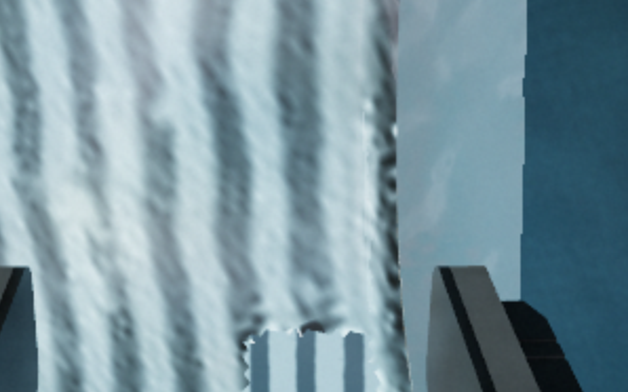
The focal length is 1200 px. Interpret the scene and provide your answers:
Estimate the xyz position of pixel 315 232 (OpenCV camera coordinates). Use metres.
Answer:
(0.000, 0.008, 0.266)

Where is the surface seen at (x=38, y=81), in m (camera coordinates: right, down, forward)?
(-0.065, -0.027, 0.280)

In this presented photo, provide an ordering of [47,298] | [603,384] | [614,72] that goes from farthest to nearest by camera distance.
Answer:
[47,298] → [603,384] → [614,72]

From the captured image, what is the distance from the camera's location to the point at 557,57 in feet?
0.793

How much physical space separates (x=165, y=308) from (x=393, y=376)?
0.192 ft

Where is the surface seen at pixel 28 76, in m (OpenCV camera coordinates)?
(-0.068, -0.028, 0.281)

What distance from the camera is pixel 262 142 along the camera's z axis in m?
0.261

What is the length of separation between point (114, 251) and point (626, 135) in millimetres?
123

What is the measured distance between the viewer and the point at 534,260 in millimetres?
262

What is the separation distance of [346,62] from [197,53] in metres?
0.034

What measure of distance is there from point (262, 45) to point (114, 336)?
92 mm

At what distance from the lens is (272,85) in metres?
0.254

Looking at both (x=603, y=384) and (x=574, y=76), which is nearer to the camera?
(x=574, y=76)

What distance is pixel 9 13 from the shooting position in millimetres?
276

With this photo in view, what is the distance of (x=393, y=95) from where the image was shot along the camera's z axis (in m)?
0.241

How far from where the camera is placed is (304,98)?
0.252 meters

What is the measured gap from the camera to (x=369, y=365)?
27.2 centimetres

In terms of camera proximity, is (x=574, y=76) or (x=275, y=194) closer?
(x=574, y=76)

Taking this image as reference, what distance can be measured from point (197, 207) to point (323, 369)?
47 millimetres

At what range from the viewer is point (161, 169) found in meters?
0.275

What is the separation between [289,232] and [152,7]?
58mm

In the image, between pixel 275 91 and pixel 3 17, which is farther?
pixel 3 17

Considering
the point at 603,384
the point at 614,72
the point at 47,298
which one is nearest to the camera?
the point at 614,72
